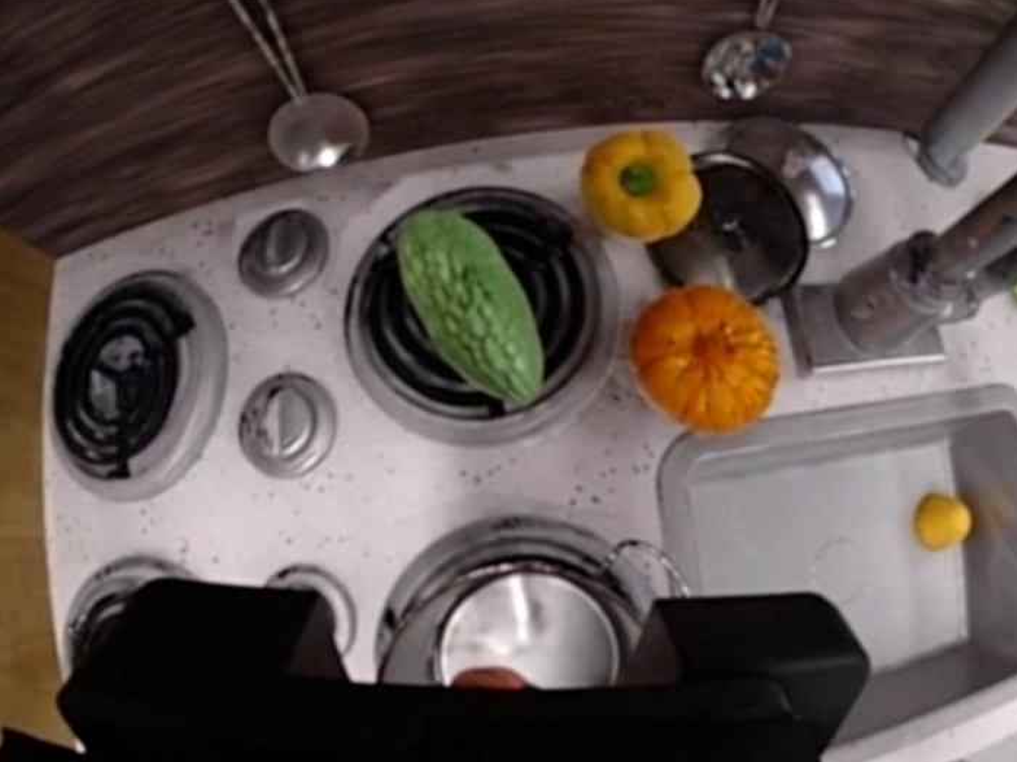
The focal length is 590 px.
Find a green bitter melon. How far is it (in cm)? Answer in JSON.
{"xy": [489, 324], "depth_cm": 20.9}
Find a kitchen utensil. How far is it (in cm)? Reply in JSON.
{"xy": [733, 76], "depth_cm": 22.4}
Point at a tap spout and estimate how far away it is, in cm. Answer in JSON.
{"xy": [1010, 206], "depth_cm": 12.5}
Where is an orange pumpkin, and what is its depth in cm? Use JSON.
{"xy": [733, 371], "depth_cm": 21.1}
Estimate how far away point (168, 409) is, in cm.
26.4
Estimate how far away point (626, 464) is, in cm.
25.9
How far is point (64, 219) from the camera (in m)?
0.26
